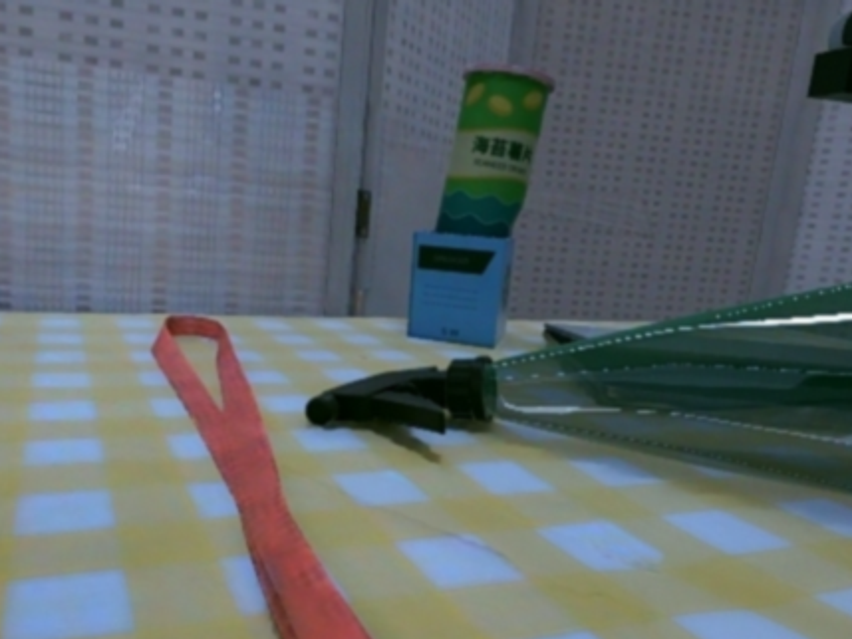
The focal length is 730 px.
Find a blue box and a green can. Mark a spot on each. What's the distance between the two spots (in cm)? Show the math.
Blue box: pixel (467, 268), depth ≈ 56.0 cm
Green can: pixel (495, 163), depth ≈ 54.9 cm
Difference in the image plane ≈ 8.0 cm
Depth difference = 56.0 − 54.9 = 1.1 cm
Distance = √(difference in the image plane² + depth difference²) = √(8.0² + 1.1²) = 8.1 cm
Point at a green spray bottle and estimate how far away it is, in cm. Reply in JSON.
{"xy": [817, 419], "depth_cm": 25.8}
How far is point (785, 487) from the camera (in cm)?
29.6
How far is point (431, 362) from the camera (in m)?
0.49
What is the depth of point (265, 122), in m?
0.70
